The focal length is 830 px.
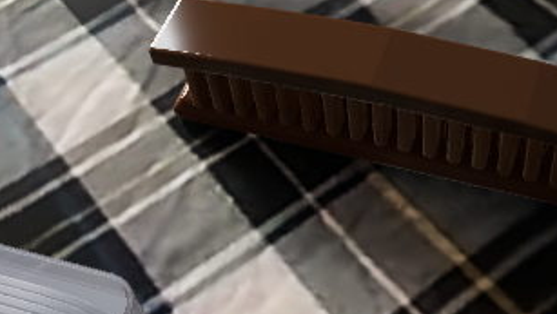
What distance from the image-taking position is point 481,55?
0.138m

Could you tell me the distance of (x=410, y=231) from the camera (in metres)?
0.148

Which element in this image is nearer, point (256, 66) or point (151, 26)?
point (256, 66)

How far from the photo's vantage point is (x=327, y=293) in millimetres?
143

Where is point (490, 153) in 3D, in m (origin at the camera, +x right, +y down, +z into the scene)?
(0.038, -0.001, 0.148)

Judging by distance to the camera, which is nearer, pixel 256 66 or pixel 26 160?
pixel 256 66

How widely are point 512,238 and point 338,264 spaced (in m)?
0.031

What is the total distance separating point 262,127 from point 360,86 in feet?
0.098

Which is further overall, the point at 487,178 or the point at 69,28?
the point at 69,28

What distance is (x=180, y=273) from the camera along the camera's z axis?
14.9cm

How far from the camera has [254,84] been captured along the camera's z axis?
0.149 meters

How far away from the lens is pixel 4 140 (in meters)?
0.172

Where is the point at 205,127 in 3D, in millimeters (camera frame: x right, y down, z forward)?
(-14, -6, 168)

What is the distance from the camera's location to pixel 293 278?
146 millimetres

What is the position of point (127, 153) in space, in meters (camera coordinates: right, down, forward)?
(-0.030, -0.001, 0.166)

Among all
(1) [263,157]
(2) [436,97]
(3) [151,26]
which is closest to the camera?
(2) [436,97]

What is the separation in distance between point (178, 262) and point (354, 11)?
69mm

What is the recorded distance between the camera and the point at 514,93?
0.133 m

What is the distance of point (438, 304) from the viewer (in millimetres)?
139

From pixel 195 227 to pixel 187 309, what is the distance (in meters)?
0.017

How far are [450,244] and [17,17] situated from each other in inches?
4.36

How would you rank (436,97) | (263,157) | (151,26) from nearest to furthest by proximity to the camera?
(436,97)
(263,157)
(151,26)

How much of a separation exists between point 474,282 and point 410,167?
0.082 feet
